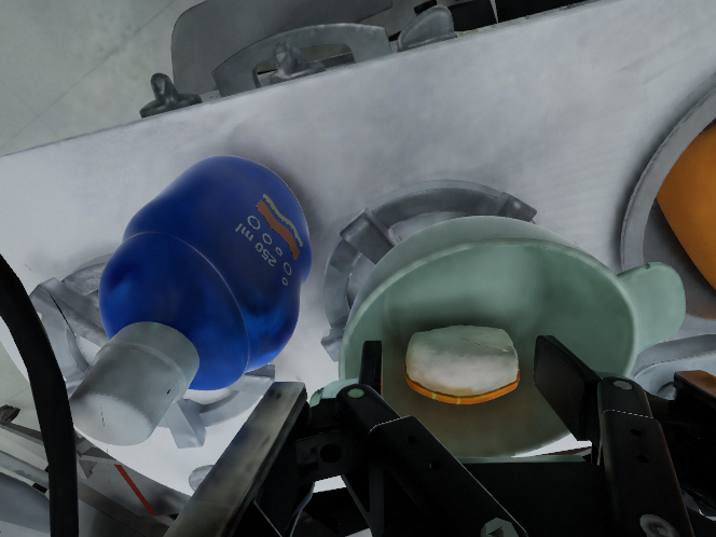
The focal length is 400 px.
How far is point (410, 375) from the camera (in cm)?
19.3
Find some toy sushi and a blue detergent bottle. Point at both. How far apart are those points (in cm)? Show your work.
Toy sushi: pixel (492, 371), depth ≈ 18.4 cm
Blue detergent bottle: pixel (222, 256), depth ≈ 13.4 cm
Gap across the image ≈ 11.6 cm
Depth gap = 18.4 - 13.4 = 5.0 cm
Total distance = √(gap across the image² + depth gap²) = √(11.6² + 5.0²) = 12.6 cm
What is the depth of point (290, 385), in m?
0.110
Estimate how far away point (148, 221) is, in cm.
13.1
